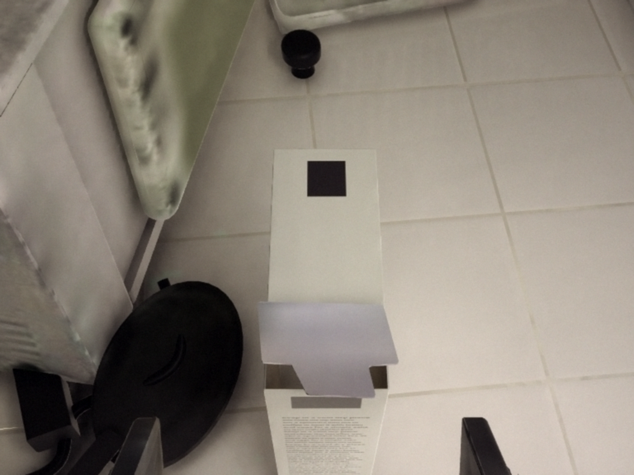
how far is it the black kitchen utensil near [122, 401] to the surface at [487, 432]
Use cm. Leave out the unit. 24.4
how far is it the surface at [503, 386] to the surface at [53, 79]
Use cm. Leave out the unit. 27.2
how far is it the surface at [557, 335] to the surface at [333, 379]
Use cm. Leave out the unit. 24.7
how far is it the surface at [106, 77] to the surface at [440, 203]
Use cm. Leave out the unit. 22.7
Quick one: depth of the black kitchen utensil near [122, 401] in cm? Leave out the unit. 37.9
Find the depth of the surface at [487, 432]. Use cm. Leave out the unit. 18.4
